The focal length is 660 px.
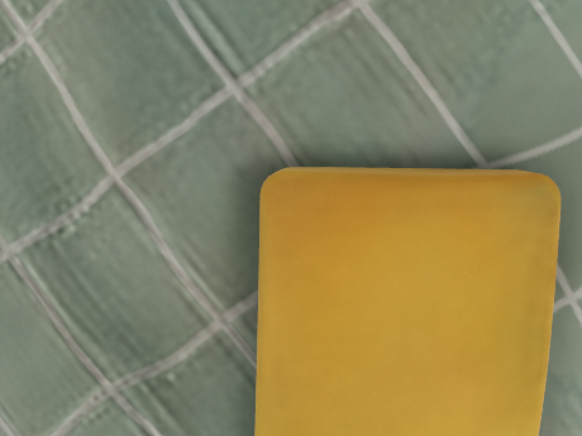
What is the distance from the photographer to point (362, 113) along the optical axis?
0.535 feet

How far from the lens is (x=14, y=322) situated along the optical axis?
0.17 metres

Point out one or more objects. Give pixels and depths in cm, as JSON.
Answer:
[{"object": "yellow sponge", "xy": [447, 335], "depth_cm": 13.4}]

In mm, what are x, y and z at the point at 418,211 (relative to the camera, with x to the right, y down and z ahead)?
(26, -1, 132)

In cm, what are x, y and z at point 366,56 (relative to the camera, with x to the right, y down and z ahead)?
(1.9, -4.1, 16.2)

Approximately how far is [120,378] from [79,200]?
1.91 inches

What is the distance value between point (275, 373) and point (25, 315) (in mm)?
75

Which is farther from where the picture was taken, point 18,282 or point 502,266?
point 18,282

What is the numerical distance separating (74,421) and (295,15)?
4.92 inches

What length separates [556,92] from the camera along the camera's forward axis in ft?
0.52

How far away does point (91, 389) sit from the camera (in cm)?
16.9

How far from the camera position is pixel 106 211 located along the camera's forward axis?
16.5 centimetres

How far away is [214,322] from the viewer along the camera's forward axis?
0.555ft

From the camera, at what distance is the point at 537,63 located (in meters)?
0.16

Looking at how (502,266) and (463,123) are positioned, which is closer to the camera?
(502,266)

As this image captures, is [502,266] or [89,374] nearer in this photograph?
[502,266]

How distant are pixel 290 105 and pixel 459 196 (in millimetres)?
53

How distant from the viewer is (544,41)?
0.16 m
